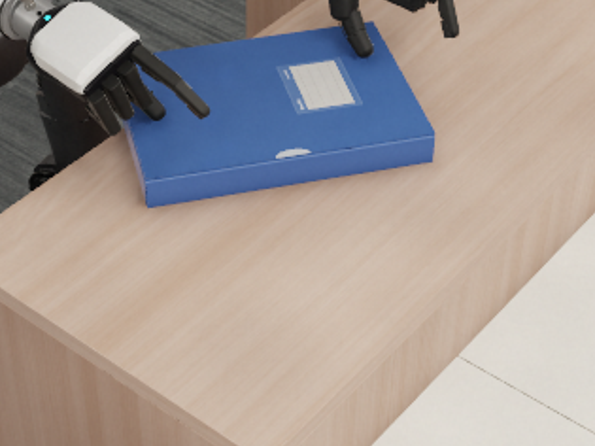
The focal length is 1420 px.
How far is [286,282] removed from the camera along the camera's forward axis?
1.407m

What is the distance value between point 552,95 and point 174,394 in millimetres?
610

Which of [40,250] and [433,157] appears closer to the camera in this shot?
[40,250]

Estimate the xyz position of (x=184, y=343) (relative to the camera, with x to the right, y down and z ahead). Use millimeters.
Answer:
(-107, 113, 1345)

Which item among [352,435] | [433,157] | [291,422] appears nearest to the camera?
[291,422]

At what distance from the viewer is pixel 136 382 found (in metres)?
1.316

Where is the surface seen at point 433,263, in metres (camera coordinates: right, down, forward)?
(0.136, 0.040, 1.431)

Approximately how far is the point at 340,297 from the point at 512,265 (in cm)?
24.5

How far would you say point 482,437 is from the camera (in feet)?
4.745

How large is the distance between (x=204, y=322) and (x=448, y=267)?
25.3cm

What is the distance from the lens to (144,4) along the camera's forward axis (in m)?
3.340

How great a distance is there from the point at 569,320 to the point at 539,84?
281 millimetres

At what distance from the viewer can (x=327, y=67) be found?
1605mm

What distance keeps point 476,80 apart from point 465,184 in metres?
0.188

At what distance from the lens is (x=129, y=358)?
52.32 inches

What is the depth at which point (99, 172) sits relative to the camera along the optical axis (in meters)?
1.524

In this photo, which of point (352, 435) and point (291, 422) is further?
point (352, 435)

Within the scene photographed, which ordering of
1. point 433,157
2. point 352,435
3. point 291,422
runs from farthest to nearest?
point 433,157 > point 352,435 > point 291,422

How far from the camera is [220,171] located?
1475 mm

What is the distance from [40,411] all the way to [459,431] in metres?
0.434

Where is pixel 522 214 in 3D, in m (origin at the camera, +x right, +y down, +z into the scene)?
(0.235, -0.009, 1.498)

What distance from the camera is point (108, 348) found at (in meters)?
1.337

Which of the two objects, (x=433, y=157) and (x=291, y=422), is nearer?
(x=291, y=422)
